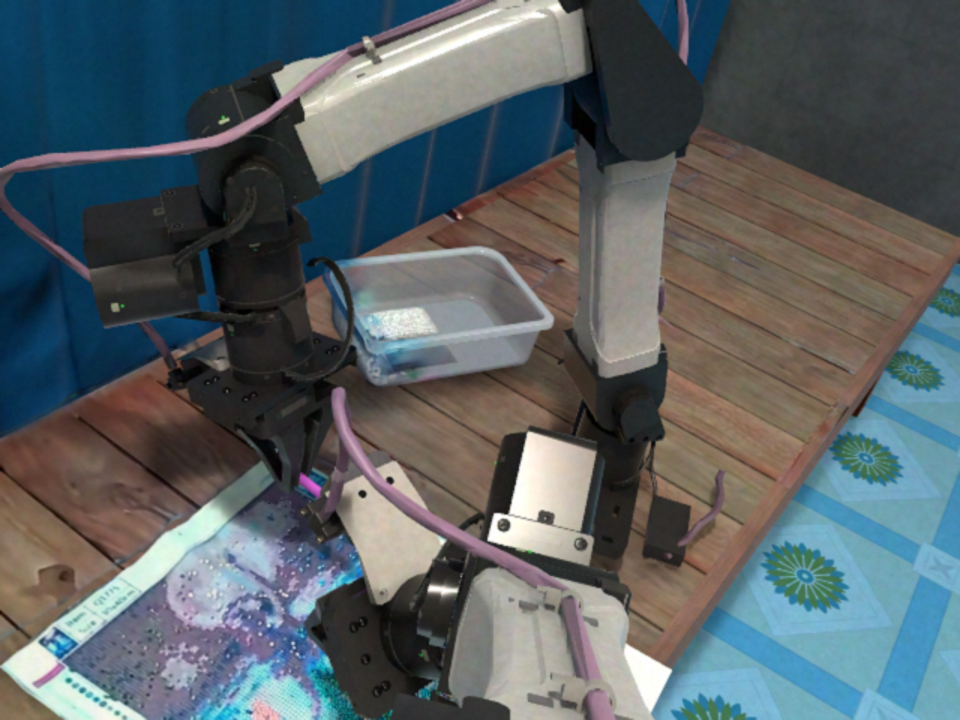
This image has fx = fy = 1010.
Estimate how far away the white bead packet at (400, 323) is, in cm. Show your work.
True size ~ 6.5 cm
Endpoints: (370, 328), (430, 319)
Apparent size = sqrt((430 - 370)**2 + (328 - 319)**2) = 61 px
Depth = focal length * true size / apparent size = 1010 * 6.5 / 61 = 107.6 cm
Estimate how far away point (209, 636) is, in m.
0.734
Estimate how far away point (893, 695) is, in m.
1.223
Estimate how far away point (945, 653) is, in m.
1.292
